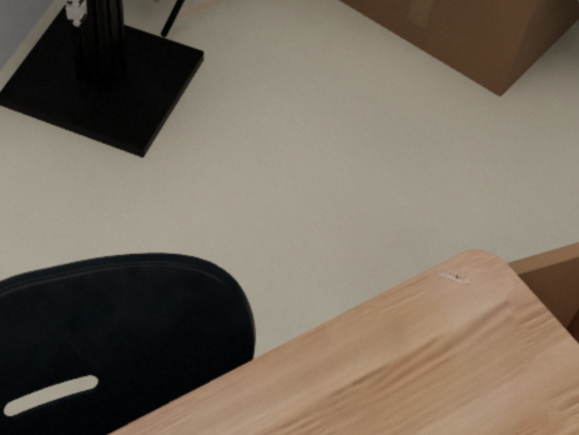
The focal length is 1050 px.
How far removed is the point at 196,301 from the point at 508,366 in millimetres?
321

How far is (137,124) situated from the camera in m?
2.129

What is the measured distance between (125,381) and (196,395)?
121mm

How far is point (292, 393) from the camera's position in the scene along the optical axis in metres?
1.041

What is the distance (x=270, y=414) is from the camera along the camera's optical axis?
102.5cm

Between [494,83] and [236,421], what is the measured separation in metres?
1.423

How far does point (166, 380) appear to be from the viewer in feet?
3.702

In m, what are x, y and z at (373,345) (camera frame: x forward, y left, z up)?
(1.080, -0.085, -0.131)

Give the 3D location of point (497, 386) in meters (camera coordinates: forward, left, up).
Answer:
(1.065, -0.206, -0.169)

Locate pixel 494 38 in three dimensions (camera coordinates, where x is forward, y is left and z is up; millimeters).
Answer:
(2192, -410, 359)

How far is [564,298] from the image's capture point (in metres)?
1.275

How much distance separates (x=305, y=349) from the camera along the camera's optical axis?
1071 mm

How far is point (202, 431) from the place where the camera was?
1.007 metres

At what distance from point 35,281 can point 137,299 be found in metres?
0.107

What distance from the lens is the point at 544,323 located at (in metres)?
1.114

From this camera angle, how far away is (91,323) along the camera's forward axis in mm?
1066

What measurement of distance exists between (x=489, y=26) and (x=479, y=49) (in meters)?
0.066
